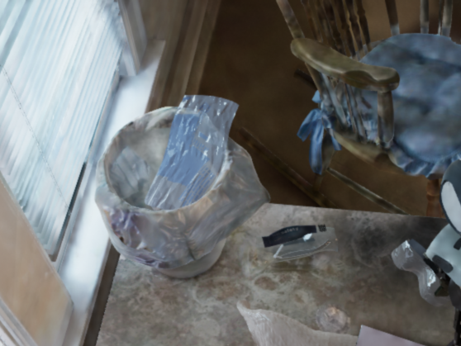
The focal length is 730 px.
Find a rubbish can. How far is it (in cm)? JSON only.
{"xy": [125, 157], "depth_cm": 128.2}
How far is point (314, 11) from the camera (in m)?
2.579
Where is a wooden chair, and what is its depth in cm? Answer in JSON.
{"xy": [342, 68], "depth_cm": 148.9}
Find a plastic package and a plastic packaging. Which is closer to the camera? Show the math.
Plastic package: at (313, 242), depth ≈ 133.9 cm
Plastic packaging: at (194, 126), depth ≈ 120.6 cm
Comparison: 120.6 < 133.9
Answer: plastic packaging
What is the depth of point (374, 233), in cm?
138.9
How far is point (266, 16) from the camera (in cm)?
259.3
